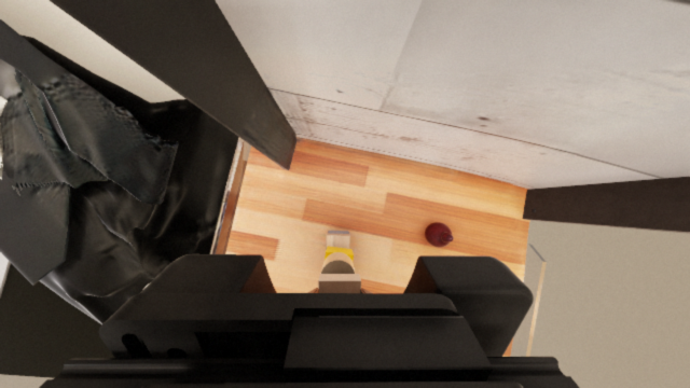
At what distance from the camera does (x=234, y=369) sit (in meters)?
0.034

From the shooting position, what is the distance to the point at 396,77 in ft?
0.403

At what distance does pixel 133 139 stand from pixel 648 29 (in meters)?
0.416

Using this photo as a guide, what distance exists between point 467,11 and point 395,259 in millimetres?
258

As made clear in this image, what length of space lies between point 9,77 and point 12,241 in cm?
22.3

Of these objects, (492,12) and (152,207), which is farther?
(152,207)

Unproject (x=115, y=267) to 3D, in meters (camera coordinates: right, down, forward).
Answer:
(-0.306, 0.099, 0.282)

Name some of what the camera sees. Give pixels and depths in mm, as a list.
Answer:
- dark red wooden bulb (439, 234): 258 mm

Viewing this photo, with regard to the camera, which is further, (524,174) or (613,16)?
(524,174)

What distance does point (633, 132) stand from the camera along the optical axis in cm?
12.7

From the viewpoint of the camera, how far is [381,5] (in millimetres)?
82

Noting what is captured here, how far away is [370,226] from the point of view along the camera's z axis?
0.285m

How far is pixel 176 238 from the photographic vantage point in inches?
13.91

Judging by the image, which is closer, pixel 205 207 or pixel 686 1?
pixel 686 1

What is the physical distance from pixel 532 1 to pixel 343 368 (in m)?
0.116

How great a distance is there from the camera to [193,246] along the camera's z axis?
0.394 metres

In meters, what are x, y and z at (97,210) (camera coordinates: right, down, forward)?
(-0.333, 0.022, 0.284)

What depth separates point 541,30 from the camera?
0.261ft
